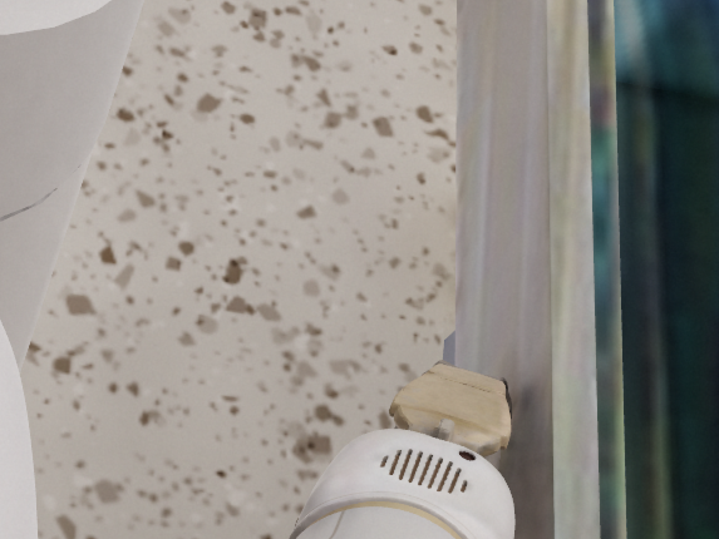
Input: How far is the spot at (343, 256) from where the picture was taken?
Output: The depth is 2.14 meters.
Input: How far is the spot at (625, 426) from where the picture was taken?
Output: The depth is 1.40 meters.
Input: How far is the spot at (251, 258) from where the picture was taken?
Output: The depth is 2.12 meters.
